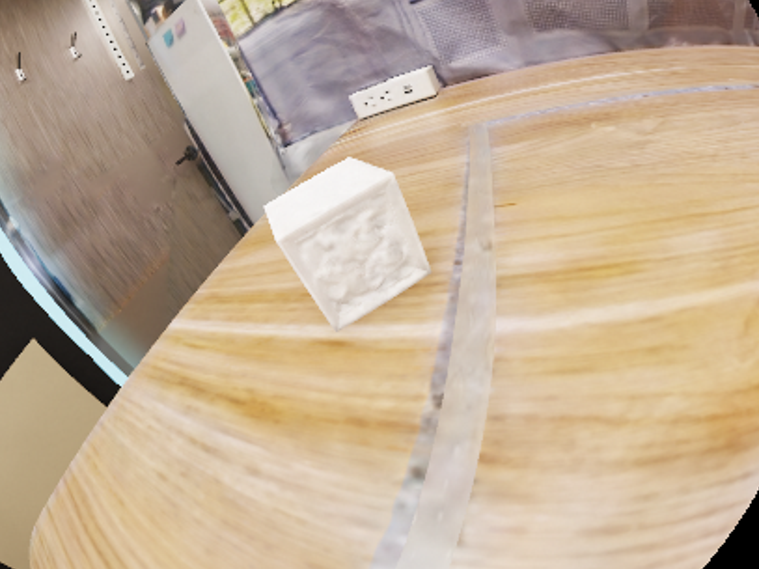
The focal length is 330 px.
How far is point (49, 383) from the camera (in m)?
0.794
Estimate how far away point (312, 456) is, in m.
0.099
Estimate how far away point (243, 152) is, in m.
1.580
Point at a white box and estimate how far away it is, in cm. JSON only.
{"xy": [368, 99], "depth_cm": 50.0}
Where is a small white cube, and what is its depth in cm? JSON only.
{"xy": [344, 252], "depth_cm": 13.3}
